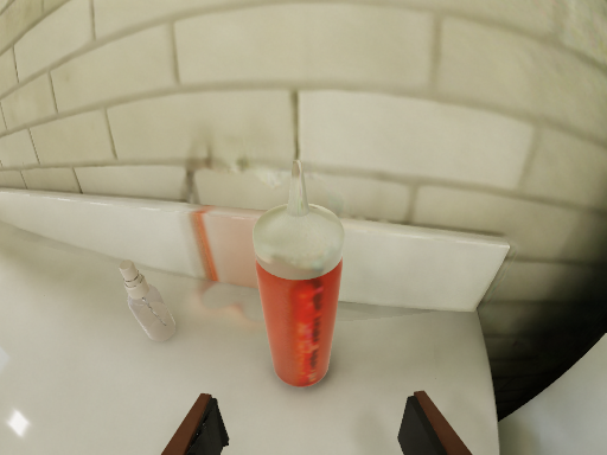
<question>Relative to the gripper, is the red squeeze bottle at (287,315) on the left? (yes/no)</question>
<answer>yes</answer>
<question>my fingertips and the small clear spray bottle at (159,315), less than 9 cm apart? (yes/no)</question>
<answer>no</answer>
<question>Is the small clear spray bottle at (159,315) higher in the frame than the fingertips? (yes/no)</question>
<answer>yes</answer>
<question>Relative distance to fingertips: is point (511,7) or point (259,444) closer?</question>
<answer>point (259,444)</answer>
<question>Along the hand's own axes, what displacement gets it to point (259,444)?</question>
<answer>4.0 cm left, 10.7 cm down, 7.8 cm forward</answer>
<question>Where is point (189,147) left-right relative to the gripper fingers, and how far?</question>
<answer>11.4 cm left</answer>
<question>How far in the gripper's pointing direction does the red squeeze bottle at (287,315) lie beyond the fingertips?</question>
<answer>about 6.8 cm</answer>
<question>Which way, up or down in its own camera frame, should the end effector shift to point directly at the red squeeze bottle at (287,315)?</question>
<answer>up</answer>
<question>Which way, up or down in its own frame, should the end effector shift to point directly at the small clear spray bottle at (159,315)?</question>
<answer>down</answer>
